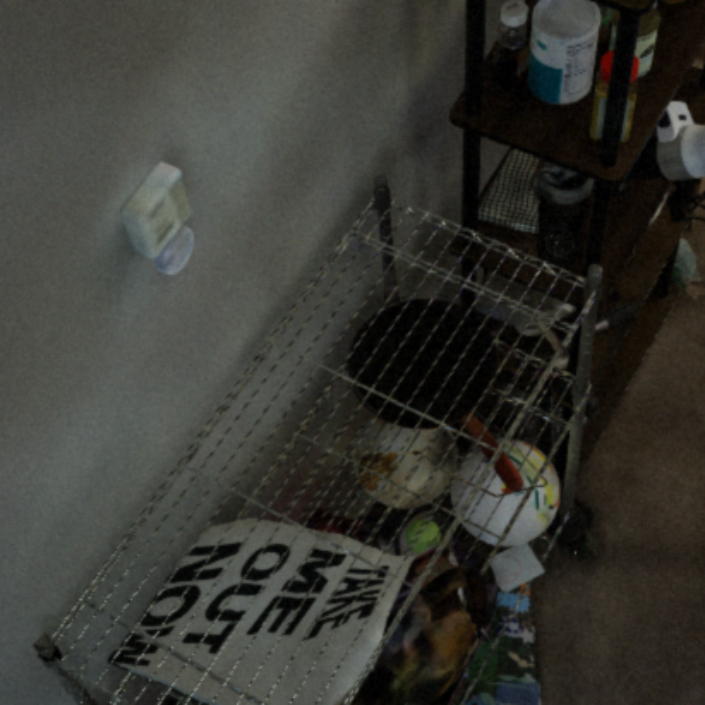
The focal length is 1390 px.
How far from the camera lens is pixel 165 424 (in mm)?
1978

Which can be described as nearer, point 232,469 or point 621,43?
point 621,43

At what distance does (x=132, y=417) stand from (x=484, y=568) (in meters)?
0.654

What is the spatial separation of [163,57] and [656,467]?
1.768 metres

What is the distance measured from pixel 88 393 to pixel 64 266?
0.729 ft

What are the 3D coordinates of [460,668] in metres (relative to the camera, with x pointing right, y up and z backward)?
(0.162, -0.474, -2.096)

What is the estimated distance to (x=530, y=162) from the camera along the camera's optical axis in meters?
2.550

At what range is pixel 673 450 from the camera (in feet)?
9.954

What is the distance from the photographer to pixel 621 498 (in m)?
2.981

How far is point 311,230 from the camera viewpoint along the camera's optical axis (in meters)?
2.167

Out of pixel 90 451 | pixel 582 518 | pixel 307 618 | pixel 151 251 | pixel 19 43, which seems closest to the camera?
pixel 19 43

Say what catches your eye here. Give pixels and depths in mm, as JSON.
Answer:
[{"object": "black shaker bottle", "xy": [558, 242], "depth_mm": 2372}, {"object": "white canister", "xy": [573, 64], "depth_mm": 2101}]

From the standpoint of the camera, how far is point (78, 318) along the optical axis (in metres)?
1.651

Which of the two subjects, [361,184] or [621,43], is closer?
[621,43]

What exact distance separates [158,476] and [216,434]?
158 millimetres

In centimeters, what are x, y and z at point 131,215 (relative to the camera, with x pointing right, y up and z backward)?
(-26.1, 16.2, -163.4)

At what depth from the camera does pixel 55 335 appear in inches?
63.85

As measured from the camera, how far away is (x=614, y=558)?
9.533ft
